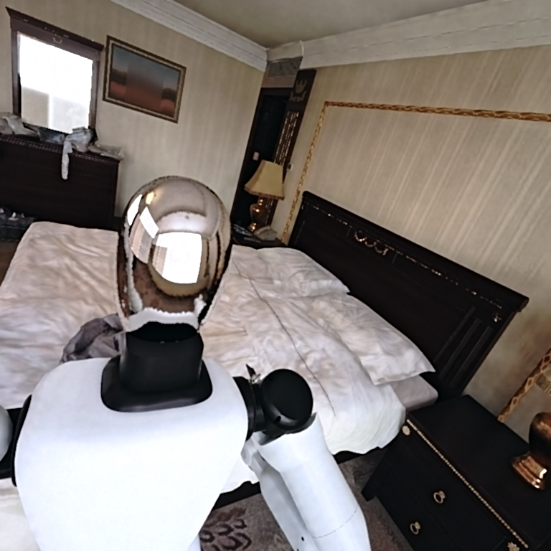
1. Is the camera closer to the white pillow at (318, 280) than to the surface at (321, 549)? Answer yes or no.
No.
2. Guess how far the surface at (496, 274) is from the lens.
1.62 meters.
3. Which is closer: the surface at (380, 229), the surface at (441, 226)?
The surface at (441, 226).
